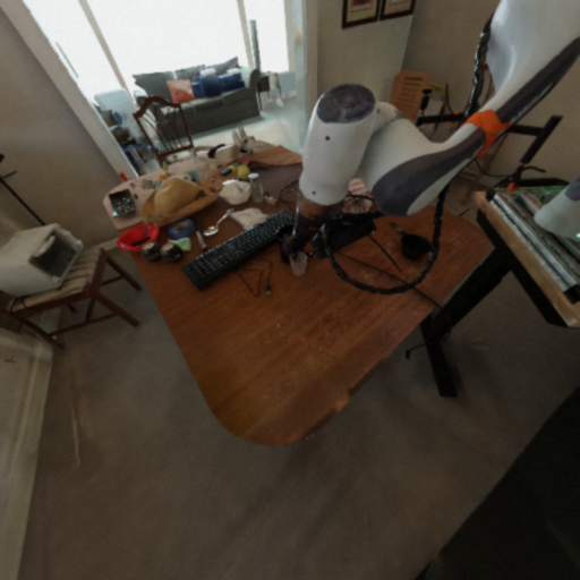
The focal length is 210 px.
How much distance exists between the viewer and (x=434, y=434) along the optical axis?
3.375ft

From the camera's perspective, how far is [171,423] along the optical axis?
3.816ft

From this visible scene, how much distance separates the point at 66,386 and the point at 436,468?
2.113 metres

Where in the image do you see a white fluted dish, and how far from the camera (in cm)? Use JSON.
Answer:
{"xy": [237, 192], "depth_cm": 98.6}

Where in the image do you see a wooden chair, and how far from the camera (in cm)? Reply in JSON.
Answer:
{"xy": [88, 261], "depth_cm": 134.2}

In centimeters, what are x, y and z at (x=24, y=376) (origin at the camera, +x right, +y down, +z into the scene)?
(-155.2, 50.6, 124.3)

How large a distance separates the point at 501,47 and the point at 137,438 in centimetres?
176.9

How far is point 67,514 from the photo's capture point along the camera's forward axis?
97.4cm

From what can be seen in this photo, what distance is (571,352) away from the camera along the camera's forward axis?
1.193 m

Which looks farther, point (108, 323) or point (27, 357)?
point (108, 323)

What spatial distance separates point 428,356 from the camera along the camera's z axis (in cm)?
123.9

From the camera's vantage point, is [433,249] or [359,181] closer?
[433,249]

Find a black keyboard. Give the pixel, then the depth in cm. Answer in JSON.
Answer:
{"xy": [230, 259], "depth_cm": 68.9}

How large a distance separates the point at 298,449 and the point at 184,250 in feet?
3.449

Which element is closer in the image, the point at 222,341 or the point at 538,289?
the point at 222,341

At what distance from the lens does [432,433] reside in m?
1.032

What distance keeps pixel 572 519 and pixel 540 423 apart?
13.25 inches

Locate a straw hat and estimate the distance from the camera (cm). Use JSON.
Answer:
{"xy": [159, 206], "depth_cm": 82.4}

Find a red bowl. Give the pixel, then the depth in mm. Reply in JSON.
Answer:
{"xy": [136, 237], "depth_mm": 830}

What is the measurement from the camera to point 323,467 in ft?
3.257

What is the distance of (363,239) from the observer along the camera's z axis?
73.7cm

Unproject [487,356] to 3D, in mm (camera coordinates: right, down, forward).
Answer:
(1136, 381, 1223)
